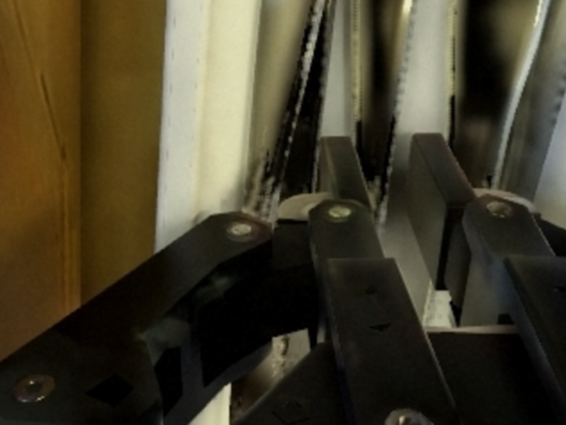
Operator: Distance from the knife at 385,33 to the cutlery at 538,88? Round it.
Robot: Around 4 cm
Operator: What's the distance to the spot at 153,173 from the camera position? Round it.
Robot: Around 18 cm
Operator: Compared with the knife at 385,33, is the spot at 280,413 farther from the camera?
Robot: No
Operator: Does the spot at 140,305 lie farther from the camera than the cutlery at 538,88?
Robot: No
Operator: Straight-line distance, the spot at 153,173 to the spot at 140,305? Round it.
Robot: Around 8 cm
